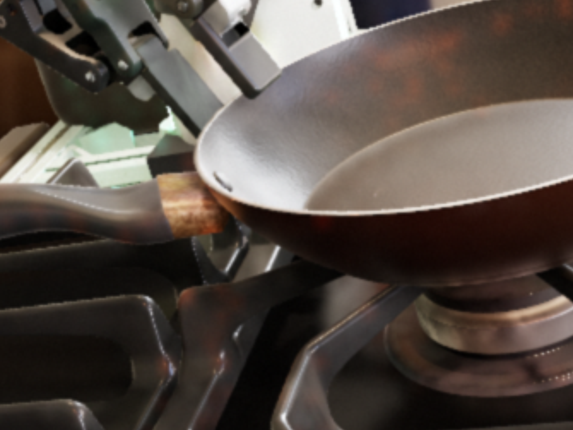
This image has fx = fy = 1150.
The pan seen at (x=536, y=182) or the surface at (x=565, y=47): which one is farther away from the camera?
=> surface at (x=565, y=47)
Does the gap between the lens and the surface at (x=404, y=317) exceed 100 cm? Write 1 for yes and 0 for no.
=> 0
Camera-to-surface at (x=180, y=65) range? In cm, please. Number only.
=> 47.6
Okay, how far behind the surface at (x=411, y=252) does the surface at (x=414, y=203) sit? In cm, please. Number only.
=> 8.1
what depth is the surface at (x=226, y=208) at
In cm, please. Number only.
=> 38.0
From this vantage point, how far off is the surface at (x=418, y=367)? In cm, please. Number only.
=> 42.4
how far between the pan seen at (x=536, y=182) and the surface at (x=565, y=47)
In cm, please. Number only.
=> 9.4
